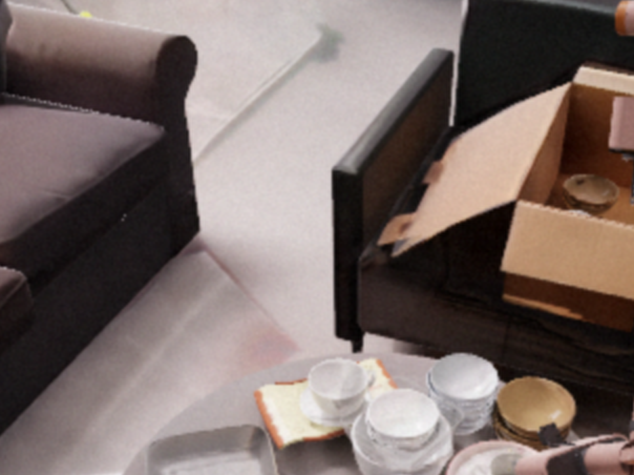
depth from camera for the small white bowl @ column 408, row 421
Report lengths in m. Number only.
1.45
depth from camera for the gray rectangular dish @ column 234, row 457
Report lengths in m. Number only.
1.48
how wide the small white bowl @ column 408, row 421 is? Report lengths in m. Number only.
0.11
